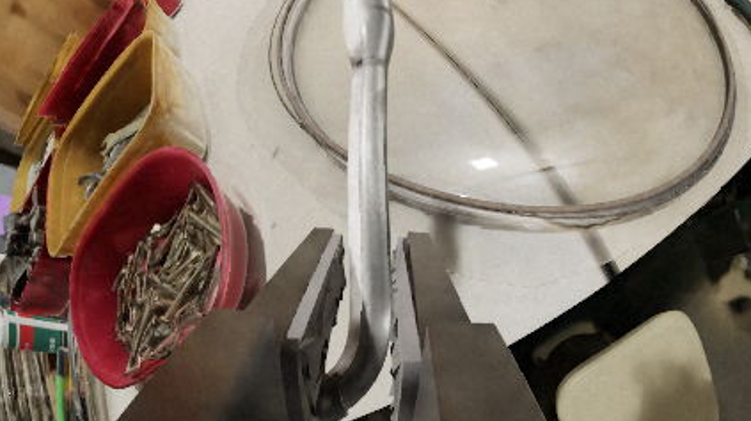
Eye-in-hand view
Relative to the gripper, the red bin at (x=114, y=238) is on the left.
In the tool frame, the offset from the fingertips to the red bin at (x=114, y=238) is 24.0 cm to the left, 4.6 cm down and 14.3 cm forward.
